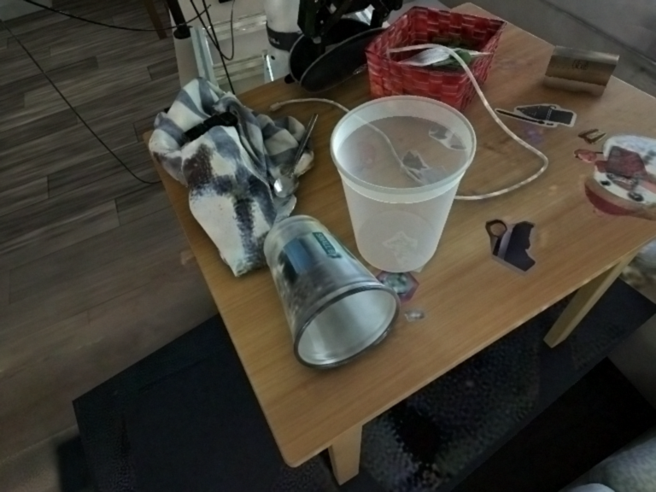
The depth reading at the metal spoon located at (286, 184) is nineteen inches.
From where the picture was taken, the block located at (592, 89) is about twenty-one inches away.
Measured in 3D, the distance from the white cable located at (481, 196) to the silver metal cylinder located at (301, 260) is nine inches.
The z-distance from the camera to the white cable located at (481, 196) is seventeen inches.
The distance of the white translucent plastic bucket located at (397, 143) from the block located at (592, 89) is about thirteen inches.
